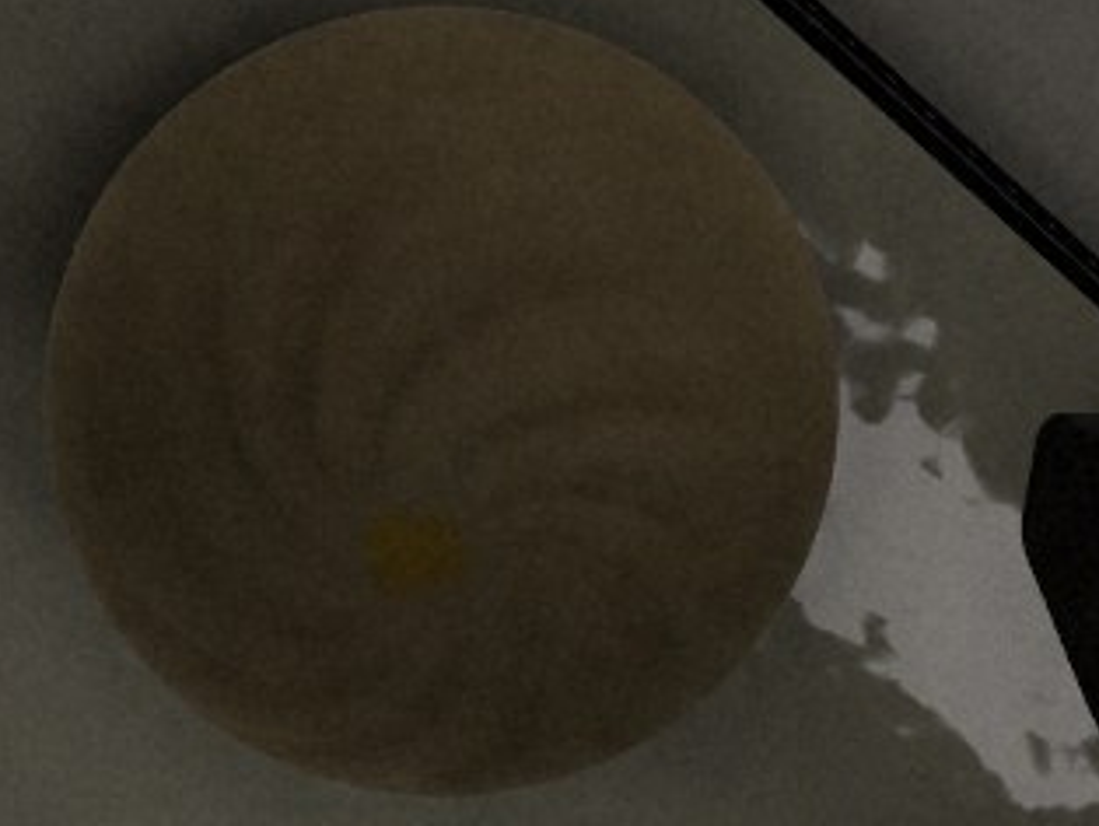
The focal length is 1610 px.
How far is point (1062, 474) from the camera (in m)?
0.107
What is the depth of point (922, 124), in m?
0.133
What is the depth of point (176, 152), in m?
0.112
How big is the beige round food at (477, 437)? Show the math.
Physical span ≈ 5.6 cm
Opposite edges: (161, 121), (722, 682)
Span in the image = sqrt((722 - 161)^2 + (682 - 121)^2) = 793 px
